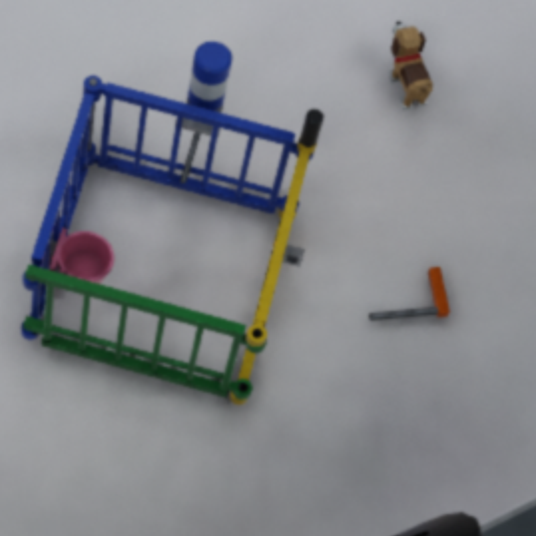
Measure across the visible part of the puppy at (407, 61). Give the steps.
Real size ≈ 6.6 cm
Edges: (402, 22), (413, 99)
Apparent size = √((413 − 402)² + (99 − 22)²) = 78 px
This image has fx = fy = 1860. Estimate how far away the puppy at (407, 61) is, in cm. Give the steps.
Distance from the camera = focal length × real size / apparent size = 1860 × 6.6 / 78 = 157.4 cm
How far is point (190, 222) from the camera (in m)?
1.477
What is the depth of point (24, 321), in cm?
139.4
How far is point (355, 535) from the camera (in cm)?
136.8
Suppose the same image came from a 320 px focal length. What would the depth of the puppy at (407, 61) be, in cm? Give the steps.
Distance from the camera = focal length × real size / apparent size = 320 × 6.6 / 78 = 27.1 cm
